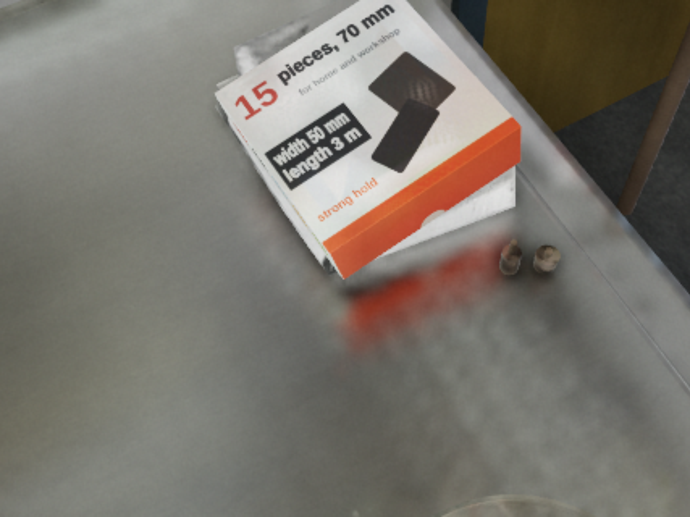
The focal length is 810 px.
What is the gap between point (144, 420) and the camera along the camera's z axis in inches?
22.16

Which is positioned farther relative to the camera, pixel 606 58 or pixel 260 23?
pixel 606 58

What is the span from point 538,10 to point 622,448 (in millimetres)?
1060

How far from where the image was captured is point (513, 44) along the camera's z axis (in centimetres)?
145.4

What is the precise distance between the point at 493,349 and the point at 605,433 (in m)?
0.093

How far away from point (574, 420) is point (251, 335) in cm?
23.5

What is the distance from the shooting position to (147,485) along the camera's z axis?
21.25 inches

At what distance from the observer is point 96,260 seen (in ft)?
2.074

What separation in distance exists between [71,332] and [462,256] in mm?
297

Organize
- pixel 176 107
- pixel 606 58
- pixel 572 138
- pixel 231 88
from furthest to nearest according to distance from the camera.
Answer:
pixel 572 138 > pixel 606 58 > pixel 176 107 > pixel 231 88

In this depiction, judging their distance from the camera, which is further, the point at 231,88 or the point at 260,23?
the point at 260,23

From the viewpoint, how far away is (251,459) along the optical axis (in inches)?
21.40

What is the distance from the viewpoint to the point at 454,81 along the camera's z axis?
570 mm

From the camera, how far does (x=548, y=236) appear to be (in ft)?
2.018

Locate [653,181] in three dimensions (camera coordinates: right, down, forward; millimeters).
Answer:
(664, -165, 1719)

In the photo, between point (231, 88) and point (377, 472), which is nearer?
point (377, 472)

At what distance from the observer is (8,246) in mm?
644

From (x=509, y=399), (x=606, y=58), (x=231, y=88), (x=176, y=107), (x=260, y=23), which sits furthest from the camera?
(x=606, y=58)

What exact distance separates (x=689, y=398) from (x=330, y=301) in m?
0.259

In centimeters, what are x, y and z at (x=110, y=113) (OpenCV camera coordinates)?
(-20.4, -12.6, 70.8)

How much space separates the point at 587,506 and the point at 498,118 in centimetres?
26.3

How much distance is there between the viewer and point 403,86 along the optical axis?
1.890ft

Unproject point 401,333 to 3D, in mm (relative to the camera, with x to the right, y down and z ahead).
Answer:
(41, 54, 583)
